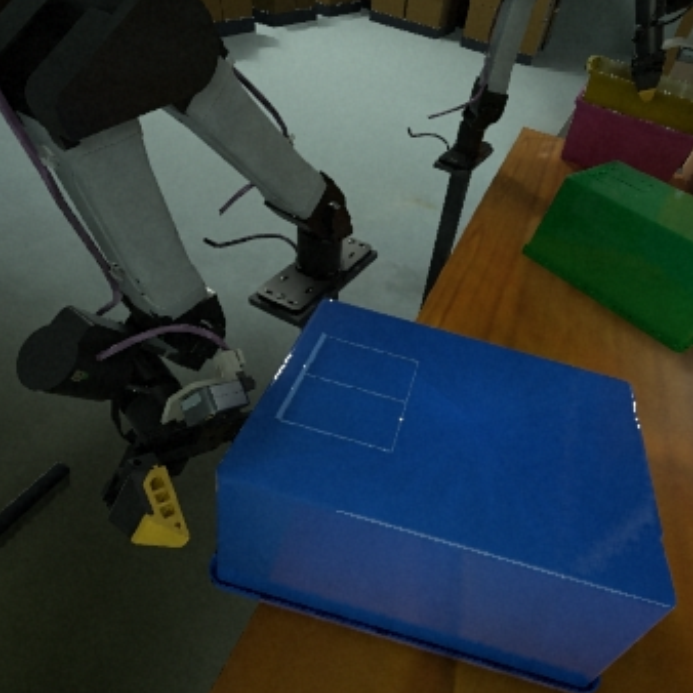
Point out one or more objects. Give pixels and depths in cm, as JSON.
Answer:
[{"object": "green plastic bin", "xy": [605, 230], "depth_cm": 62.7}, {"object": "blue plastic bin", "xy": [458, 521], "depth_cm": 25.2}]

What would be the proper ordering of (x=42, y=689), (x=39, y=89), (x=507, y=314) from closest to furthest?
(x=39, y=89)
(x=507, y=314)
(x=42, y=689)

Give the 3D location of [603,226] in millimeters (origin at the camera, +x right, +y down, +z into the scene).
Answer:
(400, -186, 627)

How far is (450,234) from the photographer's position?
3.852ft

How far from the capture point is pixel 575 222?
0.662 metres

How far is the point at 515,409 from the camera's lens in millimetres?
315

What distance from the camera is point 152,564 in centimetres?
123.1

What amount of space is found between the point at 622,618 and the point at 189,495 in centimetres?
131.0

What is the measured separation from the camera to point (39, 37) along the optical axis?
12.95 inches

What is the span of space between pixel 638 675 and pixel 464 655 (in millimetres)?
144

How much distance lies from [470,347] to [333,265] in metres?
0.313

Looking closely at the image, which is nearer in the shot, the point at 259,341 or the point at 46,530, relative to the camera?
the point at 46,530

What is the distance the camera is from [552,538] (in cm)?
24.6

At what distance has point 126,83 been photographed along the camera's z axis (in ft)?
0.987

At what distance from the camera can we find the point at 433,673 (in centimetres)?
31.8

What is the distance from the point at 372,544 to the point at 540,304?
0.514 meters

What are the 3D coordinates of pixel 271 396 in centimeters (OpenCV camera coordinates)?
(-4.7, 3.5, 31.3)
